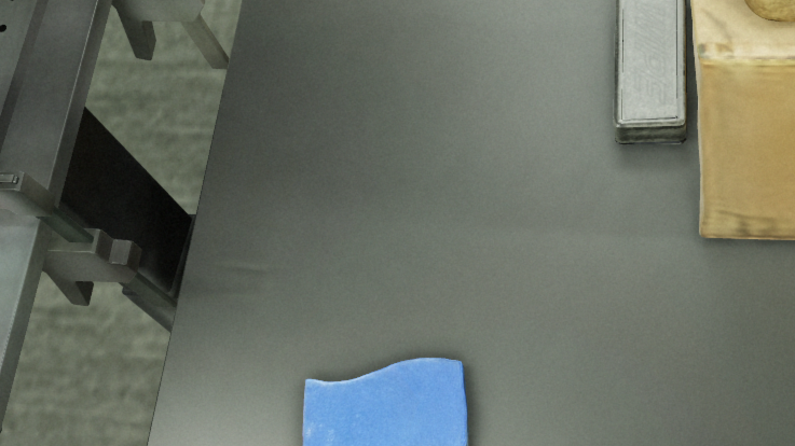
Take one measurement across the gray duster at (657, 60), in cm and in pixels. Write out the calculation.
Physical size ≈ 5.2 cm
Endpoints: (614, 60), (687, 60)
Size in the image = 687 - 614 = 73 px
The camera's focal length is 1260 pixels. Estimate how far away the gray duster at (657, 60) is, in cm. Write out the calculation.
Distance = focal length × physical size / size in the image = 1260 × 5.2 / 73 = 89.8 cm
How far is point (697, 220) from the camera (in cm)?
88.8
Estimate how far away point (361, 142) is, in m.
0.973
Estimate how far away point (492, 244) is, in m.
0.915
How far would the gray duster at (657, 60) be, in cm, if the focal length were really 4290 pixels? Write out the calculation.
Distance = focal length × physical size / size in the image = 4290 × 5.2 / 73 = 305.6 cm
